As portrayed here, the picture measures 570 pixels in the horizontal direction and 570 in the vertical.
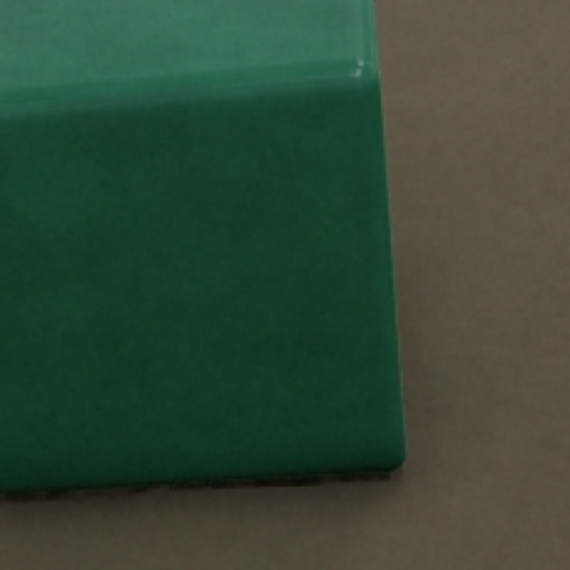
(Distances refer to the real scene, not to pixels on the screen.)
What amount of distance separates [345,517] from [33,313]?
0.130 ft

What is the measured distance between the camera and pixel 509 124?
241 mm

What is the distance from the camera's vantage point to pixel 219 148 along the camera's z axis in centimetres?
15.5

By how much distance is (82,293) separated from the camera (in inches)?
6.46

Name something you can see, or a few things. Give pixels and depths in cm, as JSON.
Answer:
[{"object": "green block", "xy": [229, 271], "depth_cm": 16.2}]

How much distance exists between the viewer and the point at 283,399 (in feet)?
0.562

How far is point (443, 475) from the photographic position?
178 mm

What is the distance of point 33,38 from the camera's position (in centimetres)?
16.3

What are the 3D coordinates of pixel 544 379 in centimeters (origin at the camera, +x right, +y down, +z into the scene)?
(3.0, 1.1, 19.0)

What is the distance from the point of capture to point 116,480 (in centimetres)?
17.8

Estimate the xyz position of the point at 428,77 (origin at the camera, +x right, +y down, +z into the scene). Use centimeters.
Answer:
(2.3, -3.3, 25.6)

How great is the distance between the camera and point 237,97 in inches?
5.97
